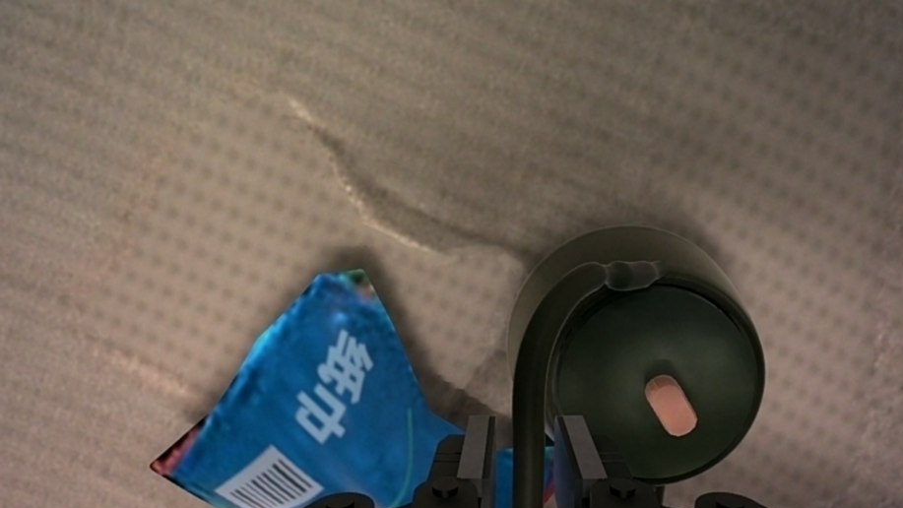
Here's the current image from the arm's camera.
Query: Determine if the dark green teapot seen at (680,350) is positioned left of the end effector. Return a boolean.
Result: false
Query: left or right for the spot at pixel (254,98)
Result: left
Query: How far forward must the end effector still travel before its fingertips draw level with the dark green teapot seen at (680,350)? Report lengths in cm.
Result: around 5.0 centimeters
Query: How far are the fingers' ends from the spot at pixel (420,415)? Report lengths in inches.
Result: around 4.0 inches
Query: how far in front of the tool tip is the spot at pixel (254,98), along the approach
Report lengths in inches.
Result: around 4.7 inches
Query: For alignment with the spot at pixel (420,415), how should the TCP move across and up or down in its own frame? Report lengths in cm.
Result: left 3.9 centimeters, down 2.4 centimeters
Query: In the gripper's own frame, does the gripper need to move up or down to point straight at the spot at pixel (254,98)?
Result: up
